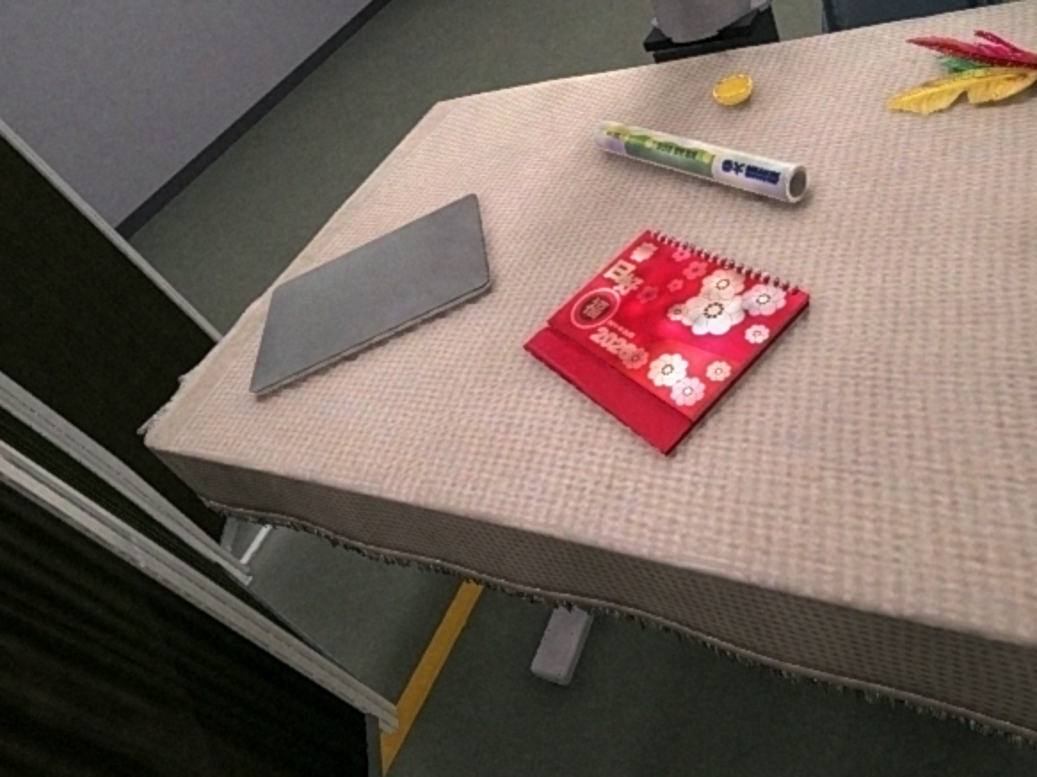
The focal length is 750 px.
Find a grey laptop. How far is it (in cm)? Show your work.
Location: (422, 258)
Edge pixels: (259, 346), (484, 238)
Size in pixels = √((484 − 259)² + (346 − 238)²) = 250 px
Actual size ≈ 30.7 cm
Distance from the camera = focal length × actual size ÷ size in pixels = 750 × 30.7 ÷ 250 = 92.1 cm
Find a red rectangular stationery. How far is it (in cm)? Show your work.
Location: (660, 352)
Edge pixels: (594, 402), (728, 259)
Size in pixels = √((728 − 594)² + (402 − 259)²) = 196 px
Actual size ≈ 18.4 cm
Distance from the camera = focal length × actual size ÷ size in pixels = 750 × 18.4 ÷ 196 = 70.4 cm
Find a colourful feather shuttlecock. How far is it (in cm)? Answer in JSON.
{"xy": [988, 75], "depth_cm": 74.0}
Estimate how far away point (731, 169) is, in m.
0.765
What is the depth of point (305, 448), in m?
0.757
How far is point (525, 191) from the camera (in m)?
0.966
